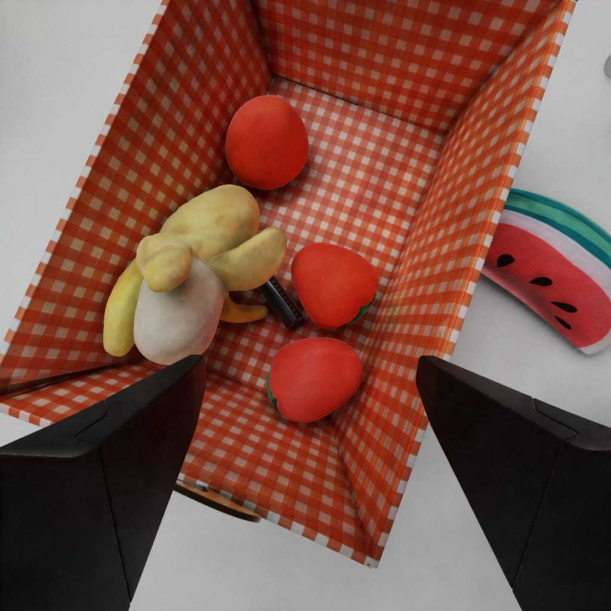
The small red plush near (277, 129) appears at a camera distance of 194 millimetres.
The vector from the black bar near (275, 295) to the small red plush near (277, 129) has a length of 98 millimetres.
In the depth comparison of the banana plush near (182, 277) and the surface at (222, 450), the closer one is the banana plush near (182, 277).
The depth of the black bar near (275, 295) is 223 millimetres.
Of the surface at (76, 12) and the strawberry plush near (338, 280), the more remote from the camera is the surface at (76, 12).
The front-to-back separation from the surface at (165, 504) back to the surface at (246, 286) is 110 millimetres.
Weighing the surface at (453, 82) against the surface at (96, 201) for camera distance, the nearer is the surface at (96, 201).
